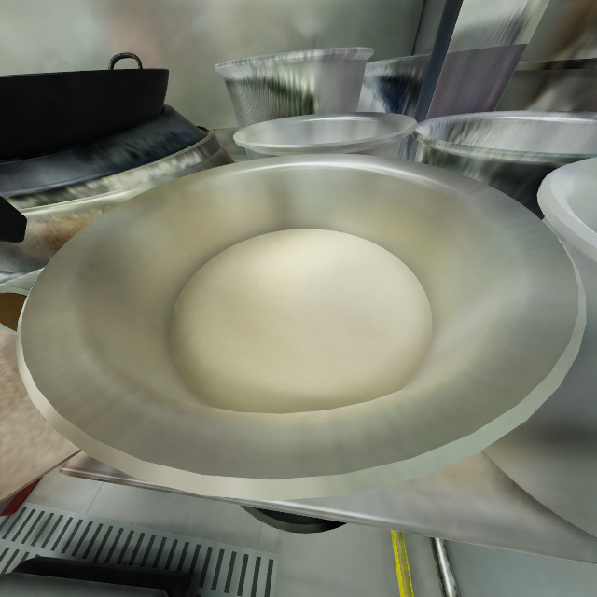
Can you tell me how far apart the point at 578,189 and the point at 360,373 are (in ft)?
0.334

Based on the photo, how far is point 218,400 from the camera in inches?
2.27

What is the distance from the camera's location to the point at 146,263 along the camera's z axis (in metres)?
0.073

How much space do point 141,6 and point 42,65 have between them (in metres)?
0.448

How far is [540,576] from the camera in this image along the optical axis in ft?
0.695

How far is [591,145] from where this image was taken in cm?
12.8

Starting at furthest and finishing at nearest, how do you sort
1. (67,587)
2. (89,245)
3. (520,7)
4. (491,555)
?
1. (67,587)
2. (491,555)
3. (520,7)
4. (89,245)

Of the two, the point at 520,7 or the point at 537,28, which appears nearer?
the point at 520,7

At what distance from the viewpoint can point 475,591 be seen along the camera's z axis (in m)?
0.294

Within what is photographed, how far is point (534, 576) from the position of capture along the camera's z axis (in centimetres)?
21.8

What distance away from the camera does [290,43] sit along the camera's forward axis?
586mm

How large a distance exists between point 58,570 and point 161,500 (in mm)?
225

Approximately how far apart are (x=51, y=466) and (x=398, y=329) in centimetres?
17.9

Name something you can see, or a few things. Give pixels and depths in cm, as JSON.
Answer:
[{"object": "black wok", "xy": [75, 105], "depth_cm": 25.6}]

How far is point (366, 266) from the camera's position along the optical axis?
0.093 metres

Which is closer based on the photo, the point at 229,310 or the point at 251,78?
the point at 229,310

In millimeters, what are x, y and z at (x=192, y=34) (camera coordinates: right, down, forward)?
(-329, -818, 598)

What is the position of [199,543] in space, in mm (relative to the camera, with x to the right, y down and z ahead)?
(-305, 752, 592)
